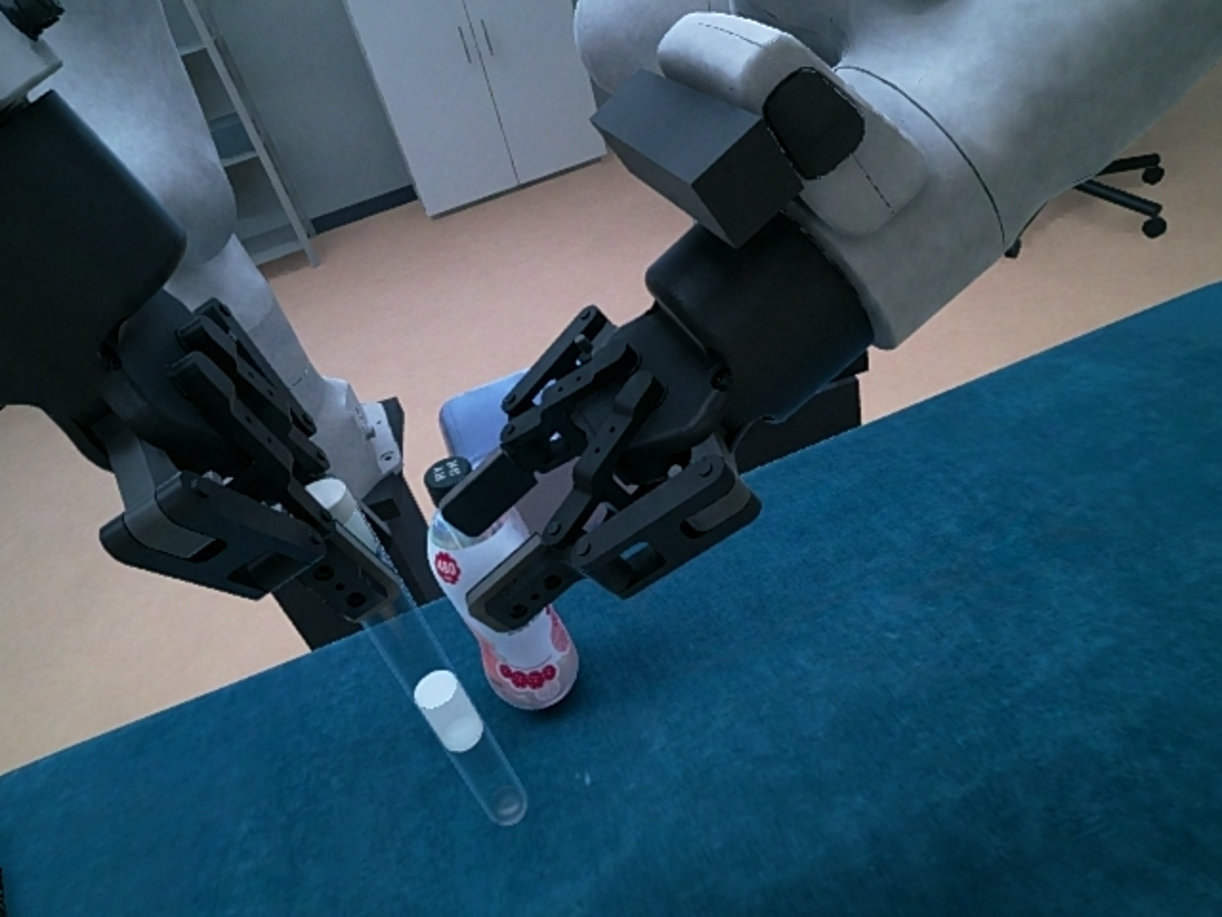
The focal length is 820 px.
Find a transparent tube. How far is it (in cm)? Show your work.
Location: (440, 679)
Endpoints: (424, 720), (467, 694)
Size in the image = √((467 - 424)² + (720 - 694)²) = 50 px
Physical size ≈ 2.0 cm
Depth = focal length · physical size / size in the image = 820 · 2.0 / 50 = 32.8 cm
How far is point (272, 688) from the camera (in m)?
0.684
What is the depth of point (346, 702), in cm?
65.4
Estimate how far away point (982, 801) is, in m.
0.480
